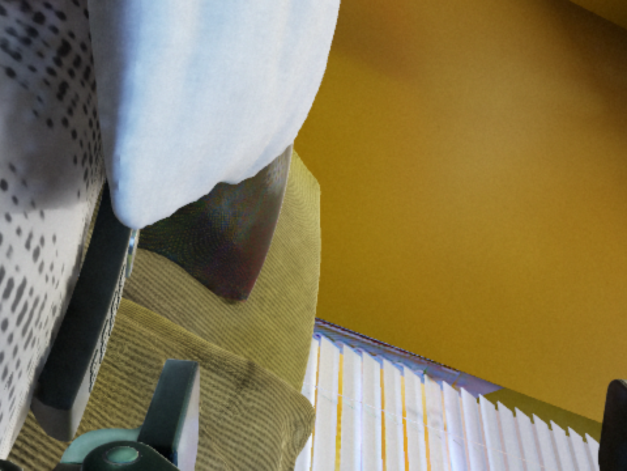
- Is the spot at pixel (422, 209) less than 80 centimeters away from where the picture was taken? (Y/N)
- N
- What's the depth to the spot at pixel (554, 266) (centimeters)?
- ~199.1 centimeters
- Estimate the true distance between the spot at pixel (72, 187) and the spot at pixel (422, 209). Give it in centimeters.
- ~166.2 centimeters
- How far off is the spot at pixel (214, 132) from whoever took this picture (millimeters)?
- ~224 millimeters
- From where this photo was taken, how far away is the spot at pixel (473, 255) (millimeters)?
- ~1853 millimeters
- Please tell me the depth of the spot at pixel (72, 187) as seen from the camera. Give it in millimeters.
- ~290 millimeters
